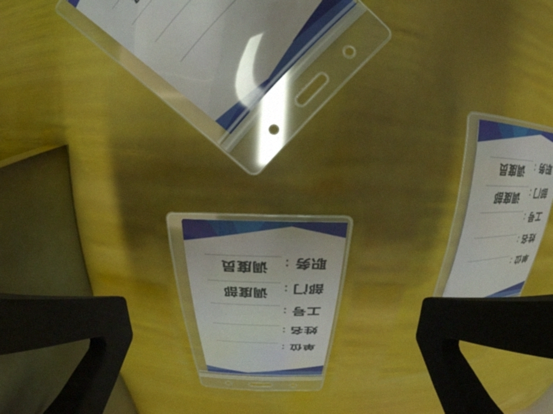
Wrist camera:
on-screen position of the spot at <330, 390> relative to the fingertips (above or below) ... below
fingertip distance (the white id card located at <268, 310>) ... 5 cm
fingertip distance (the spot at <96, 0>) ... 13 cm
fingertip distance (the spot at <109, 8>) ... 13 cm
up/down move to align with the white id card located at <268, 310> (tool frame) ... down by 2 cm
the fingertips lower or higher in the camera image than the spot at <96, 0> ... lower
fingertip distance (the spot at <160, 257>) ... 7 cm
